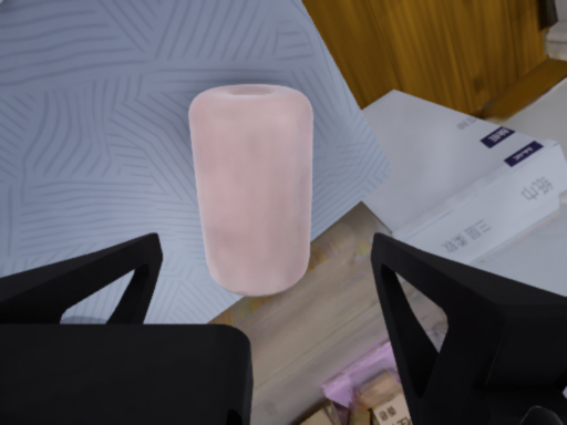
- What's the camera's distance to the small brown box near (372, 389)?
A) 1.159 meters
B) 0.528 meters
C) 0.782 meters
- B
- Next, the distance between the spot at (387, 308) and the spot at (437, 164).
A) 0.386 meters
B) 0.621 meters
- B
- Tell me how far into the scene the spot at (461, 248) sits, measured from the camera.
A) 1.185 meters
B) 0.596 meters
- B
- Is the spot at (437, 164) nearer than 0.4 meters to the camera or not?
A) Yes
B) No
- B
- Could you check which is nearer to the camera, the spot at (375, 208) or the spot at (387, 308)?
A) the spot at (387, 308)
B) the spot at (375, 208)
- A
